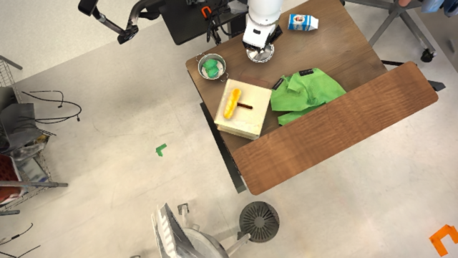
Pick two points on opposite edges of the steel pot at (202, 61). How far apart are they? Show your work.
Real span ≈ 9.9 cm
Edge pixels: (198, 66), (225, 68)
Span in the image = √((225 - 198)² + (68 - 66)²) = 27 px
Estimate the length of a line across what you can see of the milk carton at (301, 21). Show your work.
Real span ≈ 11.0 cm
Edge pixels: (288, 21), (317, 23)
Span in the image = √((317 - 288)² + (23 - 21)²) = 29 px
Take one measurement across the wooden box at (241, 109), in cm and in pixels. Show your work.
Real span ≈ 18.5 cm
Edge pixels: (235, 134), (249, 83)
Span in the image = √((249 - 235)² + (134 - 83)²) = 53 px
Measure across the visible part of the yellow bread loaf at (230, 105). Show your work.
Real span ≈ 10.2 cm
Edge pixels: (225, 118), (237, 88)
Span in the image = √((237 - 225)² + (118 - 88)²) = 32 px
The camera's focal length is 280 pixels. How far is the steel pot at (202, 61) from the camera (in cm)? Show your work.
Depth = focal length · real span / span in the image = 280 · 9.9 / 27 = 102.7 cm
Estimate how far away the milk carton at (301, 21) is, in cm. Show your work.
Depth = focal length · real span / span in the image = 280 · 11.0 / 29 = 106.2 cm
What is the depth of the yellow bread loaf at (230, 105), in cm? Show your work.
Depth = focal length · real span / span in the image = 280 · 10.2 / 32 = 89.2 cm
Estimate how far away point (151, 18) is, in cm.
107.9
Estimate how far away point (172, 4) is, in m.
1.087
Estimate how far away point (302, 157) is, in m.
0.816
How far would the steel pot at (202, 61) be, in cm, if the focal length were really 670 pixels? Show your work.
Depth = focal length · real span / span in the image = 670 · 9.9 / 27 = 245.7 cm
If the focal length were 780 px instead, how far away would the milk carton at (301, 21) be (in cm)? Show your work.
Depth = focal length · real span / span in the image = 780 · 11.0 / 29 = 295.9 cm
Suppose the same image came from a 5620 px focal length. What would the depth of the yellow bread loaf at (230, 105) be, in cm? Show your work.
Depth = focal length · real span / span in the image = 5620 · 10.2 / 32 = 1791.4 cm
